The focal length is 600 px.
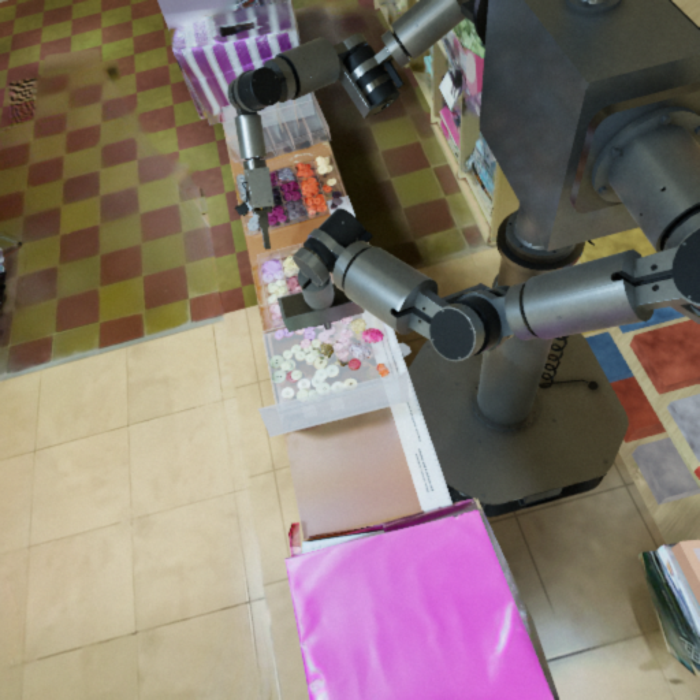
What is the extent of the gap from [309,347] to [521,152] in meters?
0.53

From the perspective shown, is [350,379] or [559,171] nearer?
[559,171]

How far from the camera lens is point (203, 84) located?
148.8cm

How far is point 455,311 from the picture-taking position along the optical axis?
30.15 inches

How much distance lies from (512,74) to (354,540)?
2.498 feet

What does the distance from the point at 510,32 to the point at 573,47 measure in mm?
165

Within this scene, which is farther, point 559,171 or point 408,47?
point 408,47

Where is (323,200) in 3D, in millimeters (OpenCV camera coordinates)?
(-62, -348, 1384)

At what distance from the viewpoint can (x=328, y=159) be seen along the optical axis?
4.786 feet

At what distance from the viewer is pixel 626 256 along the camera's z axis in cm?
65.7

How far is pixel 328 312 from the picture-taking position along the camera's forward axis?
105.5cm

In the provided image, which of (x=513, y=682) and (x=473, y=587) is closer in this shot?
(x=513, y=682)

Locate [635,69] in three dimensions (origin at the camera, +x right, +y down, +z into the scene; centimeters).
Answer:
(33.3, -32.9, 69.7)

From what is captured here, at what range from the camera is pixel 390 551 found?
3.032 feet

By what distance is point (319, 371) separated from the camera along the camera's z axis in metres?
1.15

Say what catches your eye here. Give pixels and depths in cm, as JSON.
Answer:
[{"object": "clear organizer box", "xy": [278, 137], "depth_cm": 147.2}, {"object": "clear organizer tray", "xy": [289, 250], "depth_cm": 130.6}, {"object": "clear plastic container", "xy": [369, 395], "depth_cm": 92.4}]

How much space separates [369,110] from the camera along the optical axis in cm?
121.1

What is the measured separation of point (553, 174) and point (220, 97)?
3.236 feet
